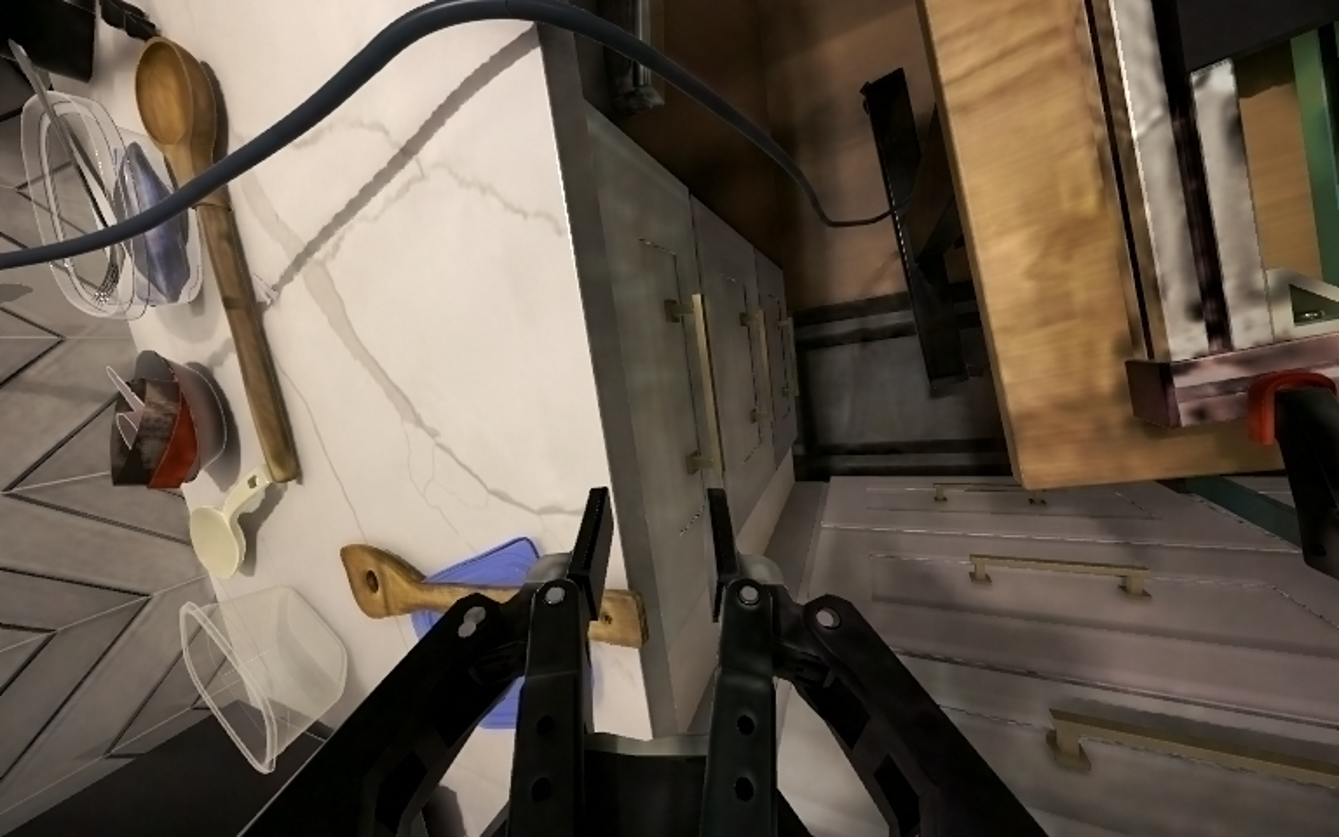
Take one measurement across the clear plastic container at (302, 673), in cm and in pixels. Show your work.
Real span ≈ 13.9 cm
Edges: (219, 601), (312, 724)
Span in the image = √((312 - 219)² + (724 - 601)²) = 154 px
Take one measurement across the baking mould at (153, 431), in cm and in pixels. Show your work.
Real span ≈ 10.7 cm
Edges: (153, 378), (153, 489)
Span in the image = 489 - 378 = 111 px
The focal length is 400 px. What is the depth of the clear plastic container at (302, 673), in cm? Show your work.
Depth = focal length × real span / span in the image = 400 × 13.9 / 154 = 36.1 cm
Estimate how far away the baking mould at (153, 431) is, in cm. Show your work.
Depth = focal length × real span / span in the image = 400 × 10.7 / 111 = 38.6 cm
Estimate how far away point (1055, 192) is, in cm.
25.8
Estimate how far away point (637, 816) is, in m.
0.068
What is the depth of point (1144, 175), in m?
0.216
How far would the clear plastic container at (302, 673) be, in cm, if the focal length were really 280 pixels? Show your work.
Depth = focal length × real span / span in the image = 280 × 13.9 / 154 = 25.3 cm
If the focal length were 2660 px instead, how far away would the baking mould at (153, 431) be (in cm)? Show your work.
Depth = focal length × real span / span in the image = 2660 × 10.7 / 111 = 256.4 cm
